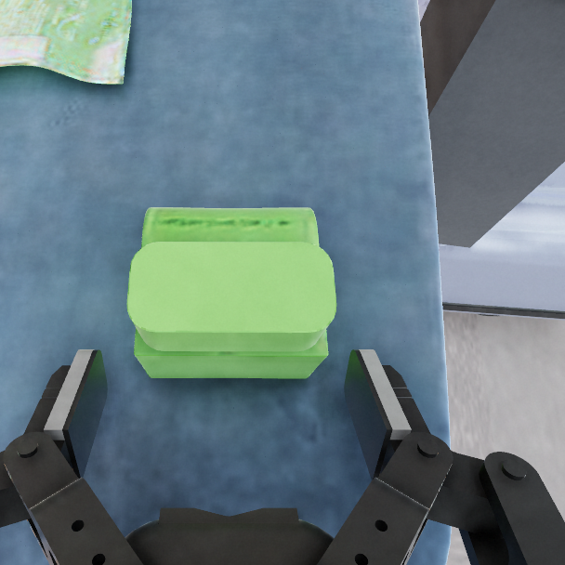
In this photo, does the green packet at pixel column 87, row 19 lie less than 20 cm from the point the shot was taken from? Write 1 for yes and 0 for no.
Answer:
0
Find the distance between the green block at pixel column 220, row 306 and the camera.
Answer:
about 12.7 cm
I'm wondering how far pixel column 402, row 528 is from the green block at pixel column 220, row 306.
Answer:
about 6.9 cm
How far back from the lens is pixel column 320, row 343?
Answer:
about 14.9 cm
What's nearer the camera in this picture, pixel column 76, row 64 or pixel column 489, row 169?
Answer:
pixel column 76, row 64
